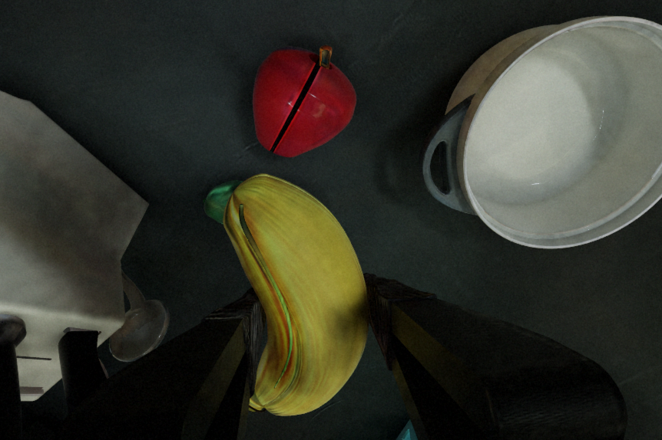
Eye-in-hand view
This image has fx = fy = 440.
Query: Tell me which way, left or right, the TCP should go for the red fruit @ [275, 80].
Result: Left.
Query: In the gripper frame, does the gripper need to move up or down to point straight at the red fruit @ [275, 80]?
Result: Up.
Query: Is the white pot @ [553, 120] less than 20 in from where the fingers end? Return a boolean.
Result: True
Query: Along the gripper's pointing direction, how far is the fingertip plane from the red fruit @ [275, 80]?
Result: ~9 cm.
